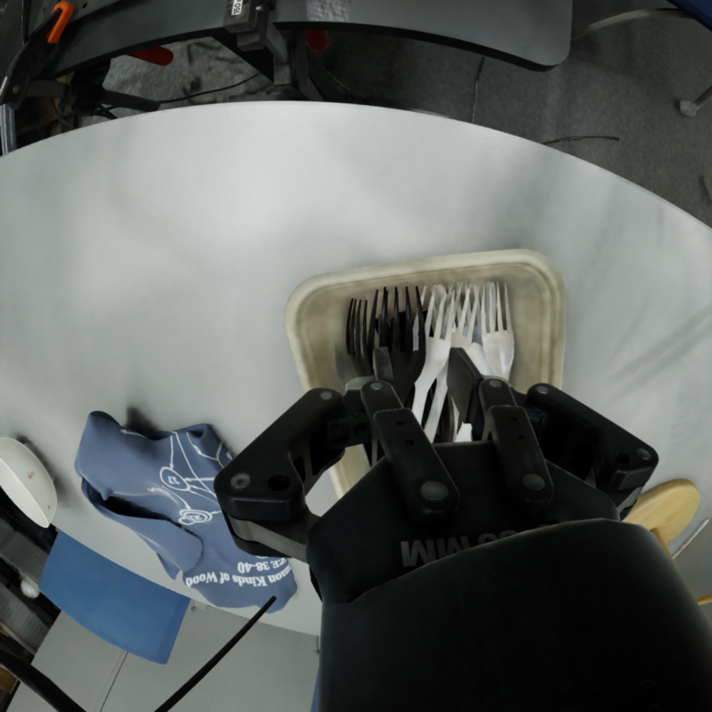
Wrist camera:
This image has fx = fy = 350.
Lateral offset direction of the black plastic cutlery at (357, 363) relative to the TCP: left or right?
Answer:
left
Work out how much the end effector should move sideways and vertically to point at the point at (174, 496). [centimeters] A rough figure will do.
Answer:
20 left and 16 down
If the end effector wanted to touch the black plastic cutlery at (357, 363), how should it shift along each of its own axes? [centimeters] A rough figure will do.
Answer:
3 left, 2 down and 4 forward
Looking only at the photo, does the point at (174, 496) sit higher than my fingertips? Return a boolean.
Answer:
false
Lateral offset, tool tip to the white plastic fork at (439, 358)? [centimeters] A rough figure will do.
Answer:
2 right
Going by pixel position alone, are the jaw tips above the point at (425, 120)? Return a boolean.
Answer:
false
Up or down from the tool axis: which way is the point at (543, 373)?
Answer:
down
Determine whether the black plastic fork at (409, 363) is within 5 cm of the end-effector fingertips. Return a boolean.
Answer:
true
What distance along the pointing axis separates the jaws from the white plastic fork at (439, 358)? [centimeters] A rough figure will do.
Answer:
4
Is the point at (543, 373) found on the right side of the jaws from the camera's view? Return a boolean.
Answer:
true
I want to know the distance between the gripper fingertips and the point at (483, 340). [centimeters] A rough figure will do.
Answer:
6
